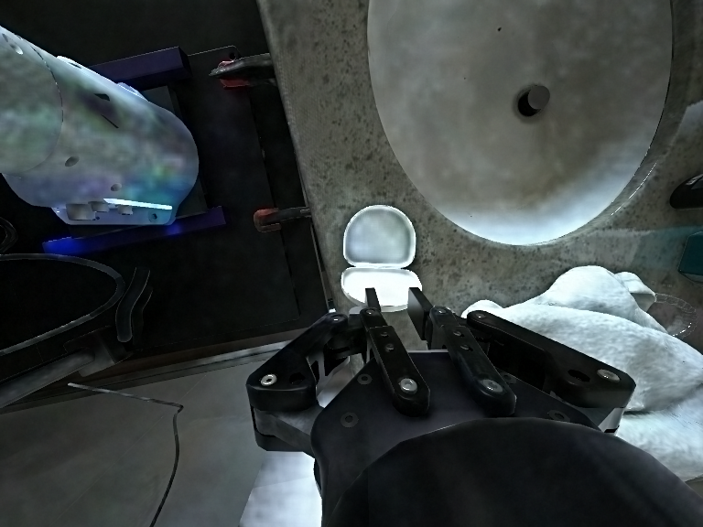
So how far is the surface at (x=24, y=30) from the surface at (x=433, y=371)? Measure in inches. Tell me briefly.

It's about 27.4 in.

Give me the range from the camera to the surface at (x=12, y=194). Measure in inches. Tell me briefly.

Looks like 14.1 in.

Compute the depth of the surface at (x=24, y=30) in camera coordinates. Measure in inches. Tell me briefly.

Roughly 13.4 in from the viewpoint.

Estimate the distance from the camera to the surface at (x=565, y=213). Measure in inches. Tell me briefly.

The depth is 12.8 in.

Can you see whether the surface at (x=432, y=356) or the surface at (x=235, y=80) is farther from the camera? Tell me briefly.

The surface at (x=235, y=80) is deeper.

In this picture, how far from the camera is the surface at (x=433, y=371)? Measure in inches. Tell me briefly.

Somewhere near 3.4 in.

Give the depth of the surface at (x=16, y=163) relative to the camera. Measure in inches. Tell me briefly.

Close to 7.0 in.

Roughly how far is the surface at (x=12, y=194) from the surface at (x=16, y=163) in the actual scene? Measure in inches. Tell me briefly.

approx 12.8 in

